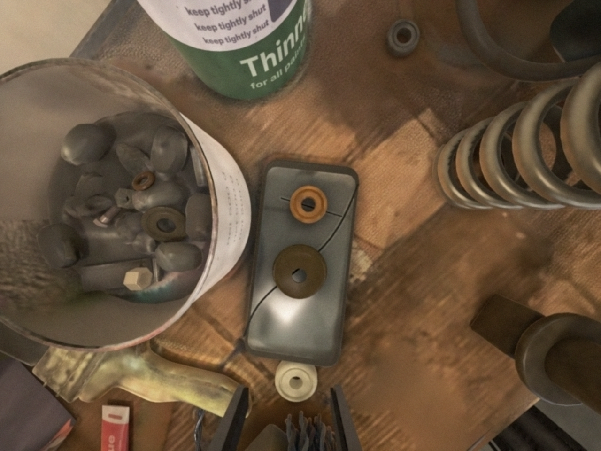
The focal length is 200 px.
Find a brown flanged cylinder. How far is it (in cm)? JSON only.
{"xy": [560, 349], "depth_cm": 12.1}
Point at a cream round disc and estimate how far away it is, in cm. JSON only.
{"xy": [310, 374], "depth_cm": 17.1}
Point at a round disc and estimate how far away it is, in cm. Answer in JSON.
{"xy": [318, 268], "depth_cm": 15.0}
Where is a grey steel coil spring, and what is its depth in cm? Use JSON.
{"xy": [523, 156], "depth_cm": 9.8}
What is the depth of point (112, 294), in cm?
14.8
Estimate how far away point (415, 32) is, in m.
0.155
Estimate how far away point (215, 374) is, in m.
0.179
